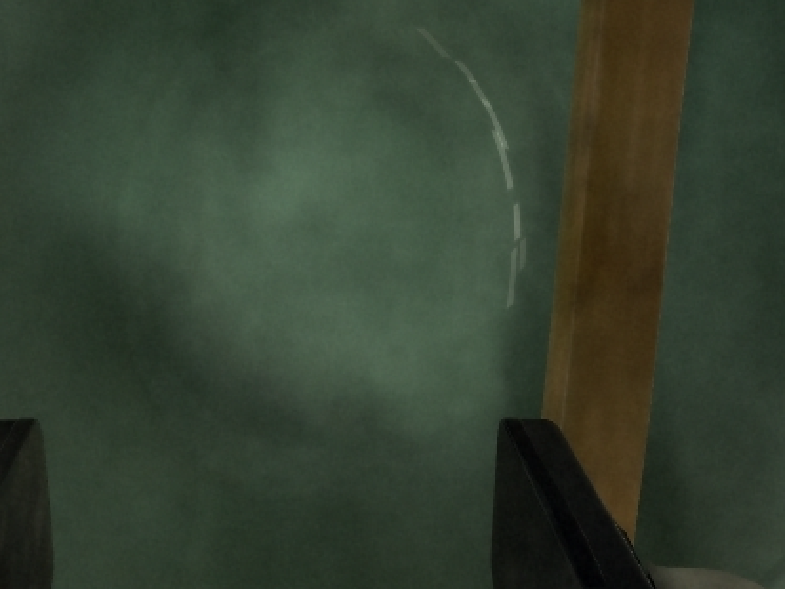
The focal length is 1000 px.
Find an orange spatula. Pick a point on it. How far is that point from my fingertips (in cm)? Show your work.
Where the fingertips would meet: pixel (276, 483), depth ≈ 12.0 cm
Orange spatula: pixel (585, 328), depth ≈ 14.7 cm
Forward = object depth - fingertip depth = 14.7 - 12.0 = 2.7 cm
Right of the fingertips ≈ 4.5 cm
Down from the fingertips ≈ -1.7 cm
Distance = √(forward² + right² + down²) = √(2.7² + 4.5² + (-1.7)²) = 5.5 cm
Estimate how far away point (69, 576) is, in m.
0.16
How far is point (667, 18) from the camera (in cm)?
13.8
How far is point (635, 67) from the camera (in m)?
0.14
